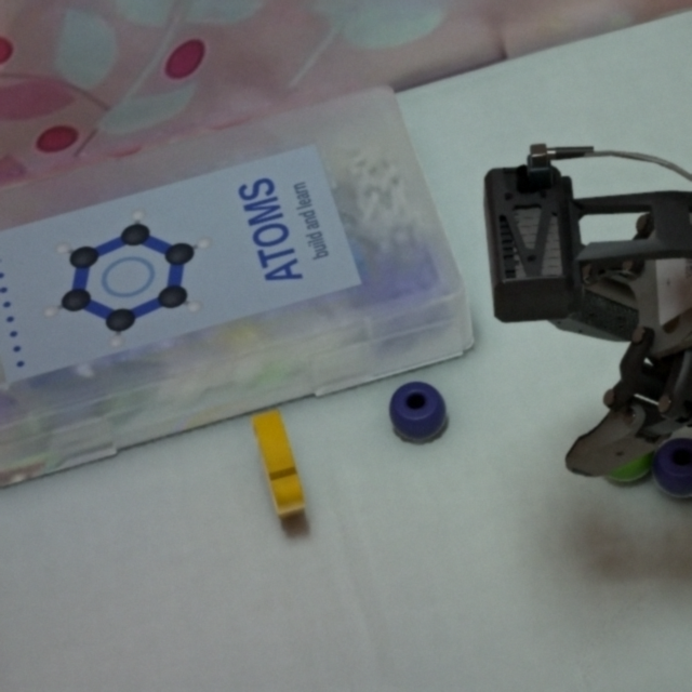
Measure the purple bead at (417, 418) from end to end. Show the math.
Real span ≈ 3.0 cm
Edge pixels: (417, 381), (417, 440)
Span in the image = 440 - 381 = 59 px
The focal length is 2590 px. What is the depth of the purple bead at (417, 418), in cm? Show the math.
Distance from the camera = focal length * real span / span in the image = 2590 * 3.0 / 59 = 131.7 cm
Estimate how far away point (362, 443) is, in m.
1.348
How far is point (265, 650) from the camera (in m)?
1.282
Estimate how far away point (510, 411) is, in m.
1.348
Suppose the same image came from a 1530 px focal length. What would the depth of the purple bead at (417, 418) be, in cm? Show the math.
Distance from the camera = focal length * real span / span in the image = 1530 * 3.0 / 59 = 77.8 cm
